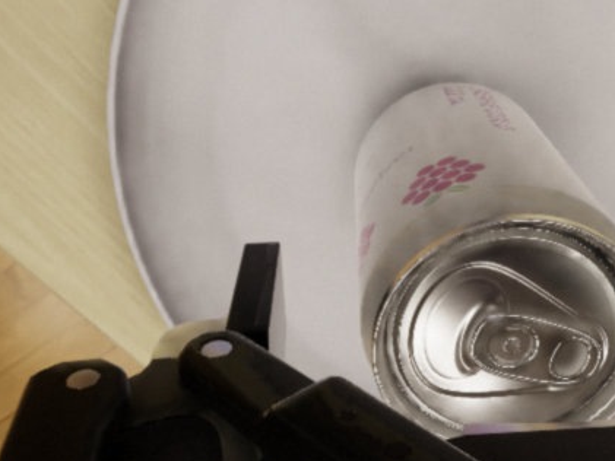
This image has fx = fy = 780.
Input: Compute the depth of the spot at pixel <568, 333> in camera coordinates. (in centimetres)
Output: 14.4 centimeters
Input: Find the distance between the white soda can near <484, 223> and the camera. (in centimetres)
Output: 13.4 centimeters
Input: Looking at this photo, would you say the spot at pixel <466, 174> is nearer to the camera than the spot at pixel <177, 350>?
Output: nope
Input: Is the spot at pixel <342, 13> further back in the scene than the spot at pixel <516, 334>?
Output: yep
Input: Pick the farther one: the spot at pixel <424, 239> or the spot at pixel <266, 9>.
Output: the spot at pixel <266, 9>
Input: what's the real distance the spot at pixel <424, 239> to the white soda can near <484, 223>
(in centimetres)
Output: 1.3 centimeters
